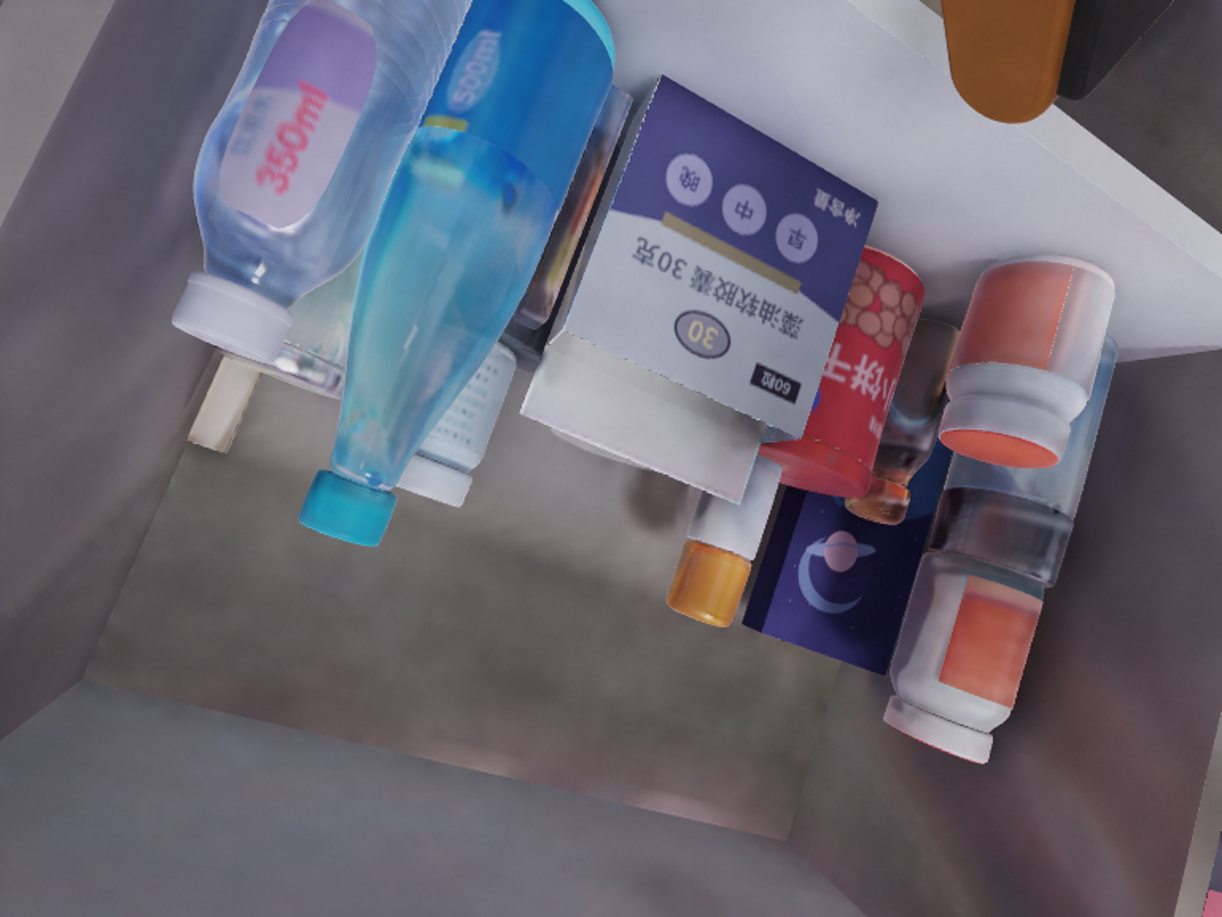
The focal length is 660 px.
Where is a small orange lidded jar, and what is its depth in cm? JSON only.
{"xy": [1038, 317], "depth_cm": 30.0}
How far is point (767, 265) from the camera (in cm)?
29.6
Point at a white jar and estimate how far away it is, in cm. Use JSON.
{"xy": [960, 623], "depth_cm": 34.2}
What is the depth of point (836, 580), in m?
0.427
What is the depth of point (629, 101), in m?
0.303
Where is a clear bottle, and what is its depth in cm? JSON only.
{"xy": [309, 88], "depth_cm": 20.3}
